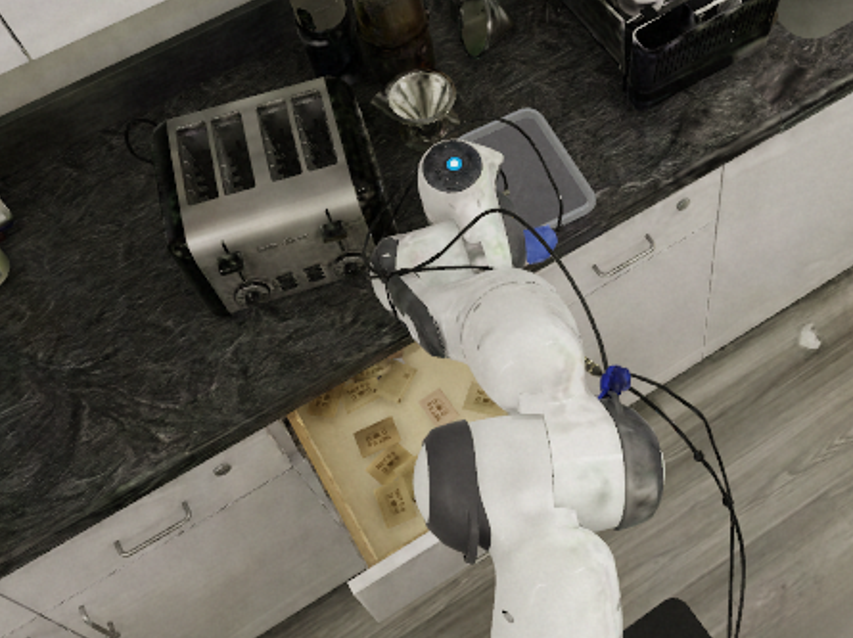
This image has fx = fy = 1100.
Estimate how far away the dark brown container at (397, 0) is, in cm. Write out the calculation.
Physical size ≈ 11.0 cm
Edge pixels: (356, 27), (424, 3)
Apparent size = √((424 − 356)² + (27 − 3)²) = 72 px
Depth = focal length × physical size / apparent size = 1100 × 11.0 / 72 = 168.1 cm
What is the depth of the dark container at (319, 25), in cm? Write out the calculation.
Physical size ≈ 8.3 cm
Edge pixels: (301, 41), (352, 23)
Apparent size = √((352 − 301)² + (41 − 23)²) = 54 px
Depth = focal length × physical size / apparent size = 1100 × 8.3 / 54 = 169.1 cm
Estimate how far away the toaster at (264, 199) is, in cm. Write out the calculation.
Physical size ≈ 29.3 cm
Edge pixels: (163, 229), (379, 165)
Apparent size = √((379 − 163)² + (229 − 165)²) = 225 px
Depth = focal length × physical size / apparent size = 1100 × 29.3 / 225 = 143.2 cm
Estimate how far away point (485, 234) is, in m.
1.254
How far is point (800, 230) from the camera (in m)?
2.128
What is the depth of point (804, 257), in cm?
224.7
